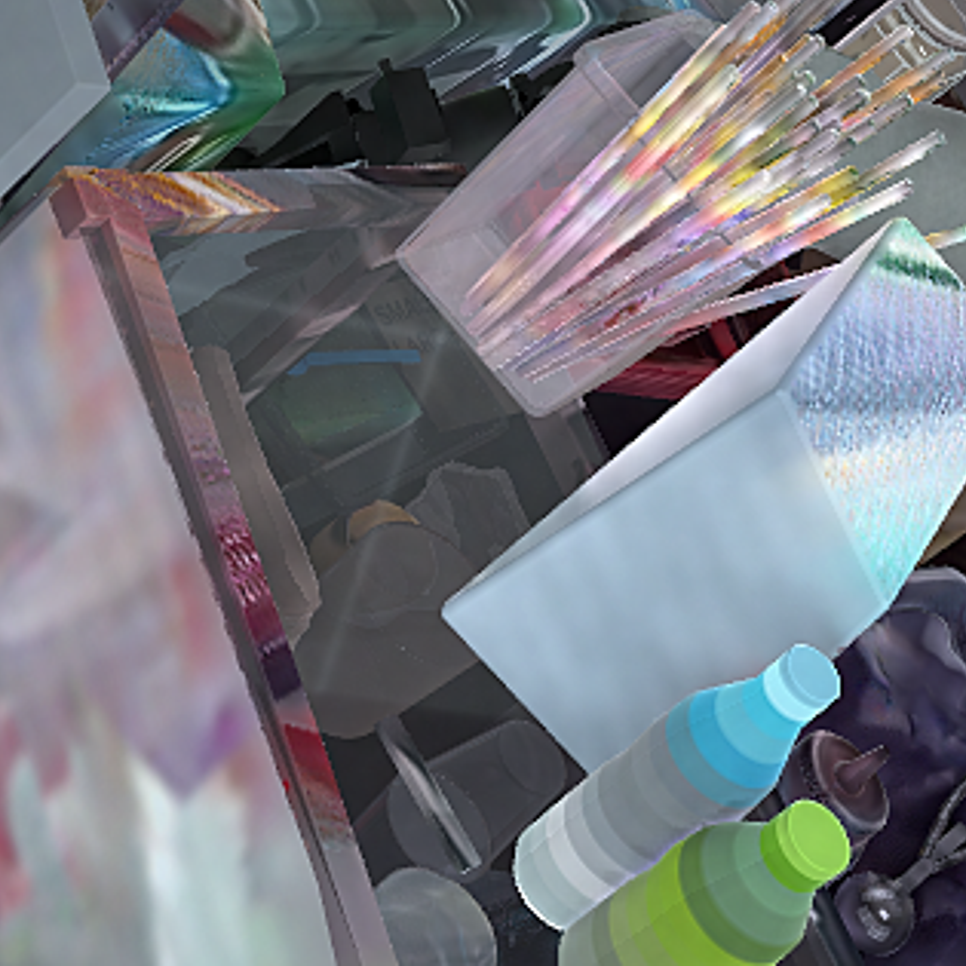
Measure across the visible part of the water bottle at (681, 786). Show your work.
Actual size ≈ 4.5 cm
Edges: (643, 733), (708, 824)
Size in the image = √((708 - 643)² + (824 - 733)²) = 112 px
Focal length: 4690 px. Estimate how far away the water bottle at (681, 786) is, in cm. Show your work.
Depth = focal length × actual size / size in the image = 4690 × 4.5 / 112 = 188.4 cm
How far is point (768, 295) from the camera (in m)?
2.084
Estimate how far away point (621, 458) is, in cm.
203.9
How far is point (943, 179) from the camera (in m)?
2.511
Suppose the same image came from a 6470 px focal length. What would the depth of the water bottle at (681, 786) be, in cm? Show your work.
Depth = focal length × actual size / size in the image = 6470 × 4.5 / 112 = 260.0 cm
